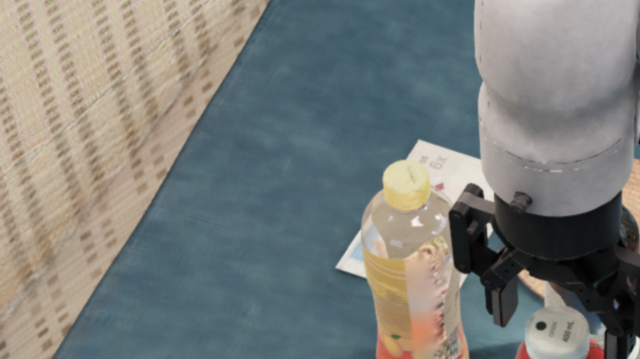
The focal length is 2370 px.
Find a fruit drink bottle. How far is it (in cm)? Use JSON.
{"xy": [415, 330], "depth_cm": 161.3}
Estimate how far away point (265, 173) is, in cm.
184.0
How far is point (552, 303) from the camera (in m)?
1.618
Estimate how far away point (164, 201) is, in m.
1.828
